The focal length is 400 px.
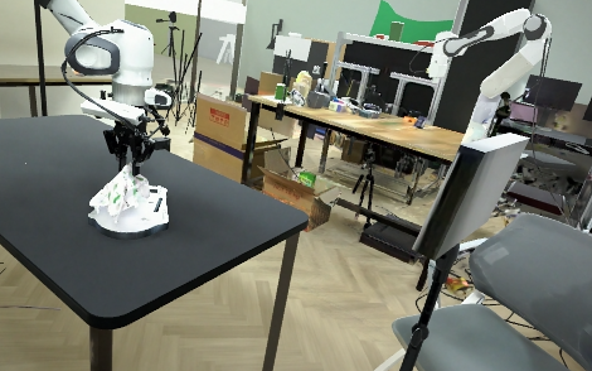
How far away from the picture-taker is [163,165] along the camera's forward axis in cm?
140.3

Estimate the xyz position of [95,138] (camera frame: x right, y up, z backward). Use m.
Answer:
(-0.795, 0.185, -1.554)

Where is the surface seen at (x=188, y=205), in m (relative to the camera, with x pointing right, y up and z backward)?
(-0.316, -0.056, -1.153)

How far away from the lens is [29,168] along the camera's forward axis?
1198mm

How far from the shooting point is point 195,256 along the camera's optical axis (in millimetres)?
915

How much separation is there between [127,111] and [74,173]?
50.3cm

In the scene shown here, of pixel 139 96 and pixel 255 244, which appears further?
pixel 255 244

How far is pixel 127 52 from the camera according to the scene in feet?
2.818

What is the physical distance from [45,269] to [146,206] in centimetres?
31.0

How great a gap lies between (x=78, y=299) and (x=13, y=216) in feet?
1.235

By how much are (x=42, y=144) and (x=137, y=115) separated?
0.787 m

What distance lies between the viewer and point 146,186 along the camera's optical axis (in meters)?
1.068

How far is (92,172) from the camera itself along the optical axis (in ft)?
4.104

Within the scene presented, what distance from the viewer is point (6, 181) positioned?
1098mm

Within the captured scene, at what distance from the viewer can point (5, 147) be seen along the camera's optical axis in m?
1.320

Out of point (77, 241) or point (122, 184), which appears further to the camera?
point (122, 184)

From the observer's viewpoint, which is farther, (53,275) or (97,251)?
(97,251)
